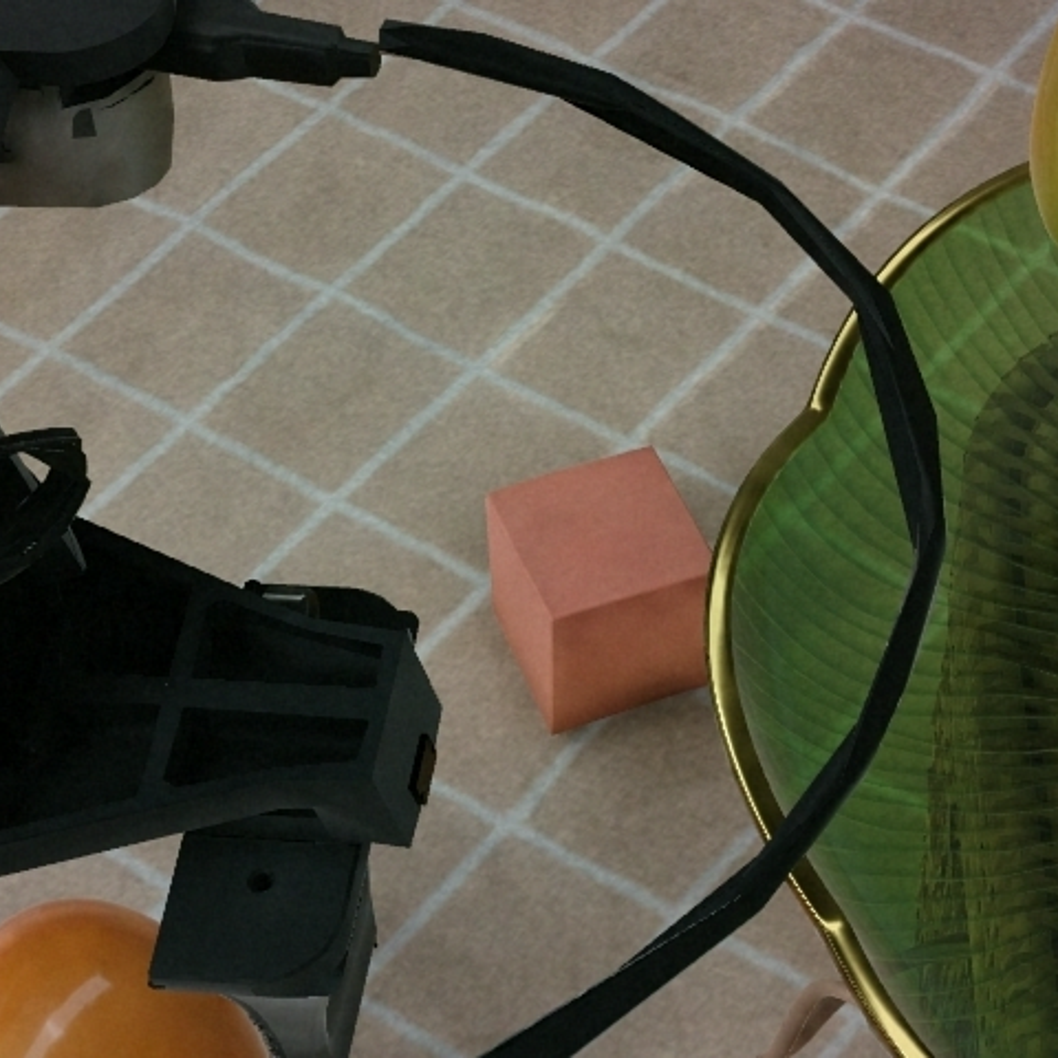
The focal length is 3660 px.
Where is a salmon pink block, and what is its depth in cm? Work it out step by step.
Pixel: (571, 552)
Edges: (566, 469), (642, 705)
Span in pixels = √((642 - 566)² + (705 - 469)²) = 248 px
Physical span ≈ 4.7 cm
Depth = focal length × physical span / span in pixels = 3660 × 4.7 / 248 = 69.4 cm
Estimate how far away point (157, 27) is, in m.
0.44
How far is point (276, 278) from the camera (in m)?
0.79
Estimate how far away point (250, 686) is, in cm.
42.5
